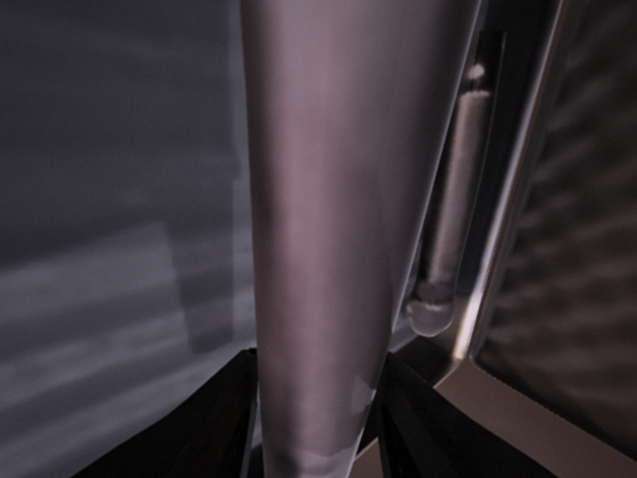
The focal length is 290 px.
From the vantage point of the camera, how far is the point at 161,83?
0.121 metres

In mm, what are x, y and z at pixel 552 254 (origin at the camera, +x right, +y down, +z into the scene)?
(215, 15, 284)

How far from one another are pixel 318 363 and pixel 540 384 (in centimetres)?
36.5

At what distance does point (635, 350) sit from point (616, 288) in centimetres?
5.2

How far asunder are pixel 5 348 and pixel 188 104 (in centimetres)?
12.6

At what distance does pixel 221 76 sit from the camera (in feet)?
0.446

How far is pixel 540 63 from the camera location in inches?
9.61

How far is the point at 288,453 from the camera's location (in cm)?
7.8

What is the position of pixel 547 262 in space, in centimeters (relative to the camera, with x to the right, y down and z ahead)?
(21.4, 2.3, 28.8)

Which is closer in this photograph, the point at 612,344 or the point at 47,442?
the point at 47,442

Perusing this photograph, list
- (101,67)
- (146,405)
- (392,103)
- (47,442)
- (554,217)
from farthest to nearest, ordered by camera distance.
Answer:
(554,217) > (146,405) > (47,442) > (101,67) > (392,103)

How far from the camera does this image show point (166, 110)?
125 mm

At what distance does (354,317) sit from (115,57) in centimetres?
12.9

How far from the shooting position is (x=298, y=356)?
63 millimetres

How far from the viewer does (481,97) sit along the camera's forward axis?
23.1 cm

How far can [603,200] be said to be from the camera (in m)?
0.250

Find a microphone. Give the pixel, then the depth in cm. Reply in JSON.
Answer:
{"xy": [382, 101], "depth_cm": 4.2}

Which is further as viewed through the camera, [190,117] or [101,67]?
[190,117]
